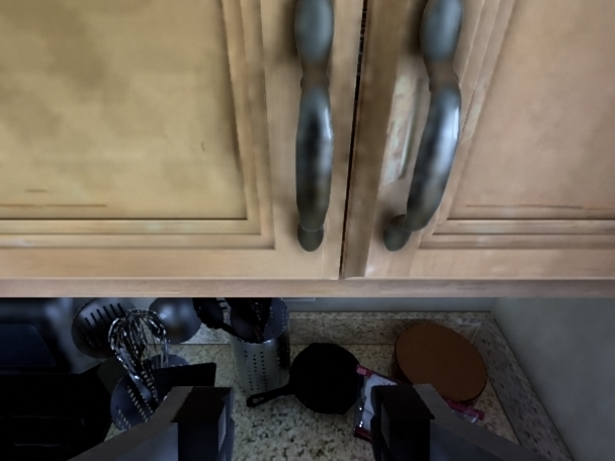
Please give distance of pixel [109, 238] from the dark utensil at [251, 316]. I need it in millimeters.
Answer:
380
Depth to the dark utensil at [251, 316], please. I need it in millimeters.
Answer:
547
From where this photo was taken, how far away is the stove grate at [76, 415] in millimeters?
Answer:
587
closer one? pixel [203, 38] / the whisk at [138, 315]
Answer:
pixel [203, 38]
